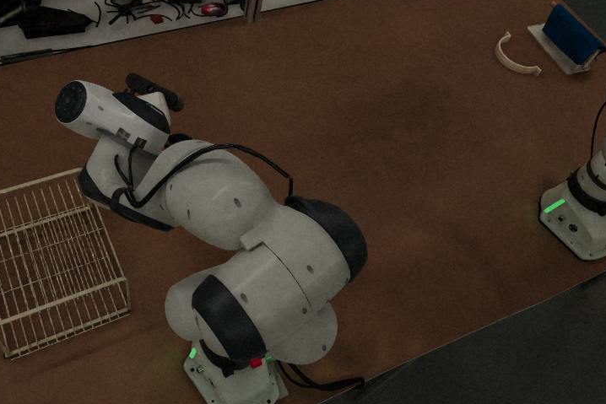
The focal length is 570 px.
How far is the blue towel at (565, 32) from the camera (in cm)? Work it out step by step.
Actual size ~ 21.9 cm
Edge pixels: (548, 16), (596, 60)
Size in the image = sqrt((596 - 548)**2 + (60 - 16)**2) = 65 px
Distance = focal length * actual size / size in the image = 570 * 21.9 / 65 = 192.0 cm
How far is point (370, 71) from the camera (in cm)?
181.5
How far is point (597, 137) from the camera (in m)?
1.78
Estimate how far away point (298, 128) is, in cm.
164.4
